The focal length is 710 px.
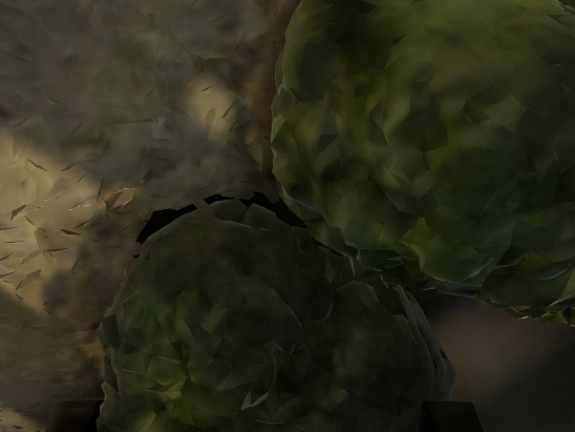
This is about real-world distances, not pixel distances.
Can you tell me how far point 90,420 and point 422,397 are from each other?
0.156ft

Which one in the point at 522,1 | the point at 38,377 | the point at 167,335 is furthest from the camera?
the point at 38,377

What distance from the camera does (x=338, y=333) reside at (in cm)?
9.4

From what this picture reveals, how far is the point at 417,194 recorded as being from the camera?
6.4 centimetres

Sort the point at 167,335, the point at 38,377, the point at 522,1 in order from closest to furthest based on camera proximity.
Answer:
the point at 522,1 < the point at 167,335 < the point at 38,377

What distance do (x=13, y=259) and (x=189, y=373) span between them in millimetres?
28

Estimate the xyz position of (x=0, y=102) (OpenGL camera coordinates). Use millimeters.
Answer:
(-32, 13, -80)

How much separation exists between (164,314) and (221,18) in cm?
3.6

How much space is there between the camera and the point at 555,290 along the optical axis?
0.265 ft

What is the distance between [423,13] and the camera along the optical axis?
65 mm

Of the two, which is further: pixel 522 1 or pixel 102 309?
pixel 102 309

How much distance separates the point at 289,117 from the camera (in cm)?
7.5

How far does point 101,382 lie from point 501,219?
2.83 inches

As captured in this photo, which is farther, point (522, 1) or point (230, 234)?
point (230, 234)

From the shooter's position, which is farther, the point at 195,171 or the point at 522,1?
the point at 195,171

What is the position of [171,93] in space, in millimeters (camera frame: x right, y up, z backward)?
(-14, 14, -83)

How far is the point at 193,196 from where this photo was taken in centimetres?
9.3

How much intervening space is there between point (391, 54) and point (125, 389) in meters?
0.05

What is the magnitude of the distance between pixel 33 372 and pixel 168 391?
0.03m

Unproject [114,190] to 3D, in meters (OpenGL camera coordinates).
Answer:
(-0.022, 0.003, -0.090)

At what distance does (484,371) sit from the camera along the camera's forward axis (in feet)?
0.44

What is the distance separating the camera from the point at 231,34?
80 mm

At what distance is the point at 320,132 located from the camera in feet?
0.23
